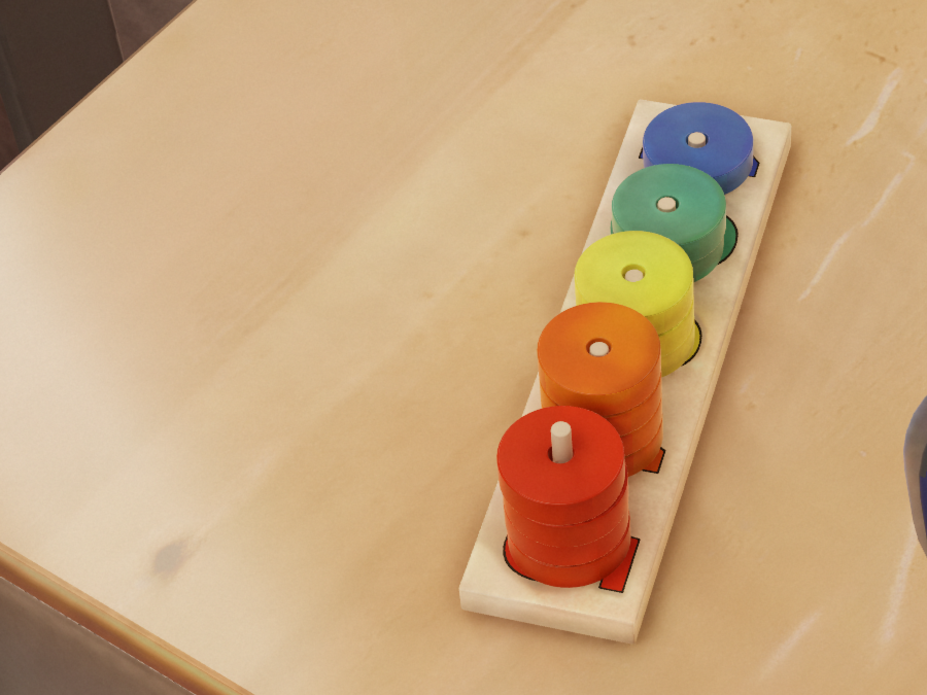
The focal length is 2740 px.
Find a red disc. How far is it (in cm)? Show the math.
Pixel: (530, 436)
Endpoints: (497, 465), (625, 465)
Apparent span = 625 − 497 = 128 px
Actual span ≈ 3.7 cm
Distance = focal length × actual span / apparent span = 2740 × 3.7 / 128 = 79.2 cm
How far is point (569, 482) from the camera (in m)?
0.780
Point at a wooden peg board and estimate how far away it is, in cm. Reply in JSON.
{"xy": [581, 614], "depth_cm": 80.1}
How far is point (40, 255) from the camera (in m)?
0.921
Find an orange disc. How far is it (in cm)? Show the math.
Pixel: (629, 375)
Endpoints: (537, 358), (661, 358)
Apparent span = 661 − 537 = 124 px
Actual span ≈ 3.6 cm
Distance = focal length × actual span / apparent span = 2740 × 3.6 / 124 = 79.5 cm
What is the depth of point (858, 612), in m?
0.810
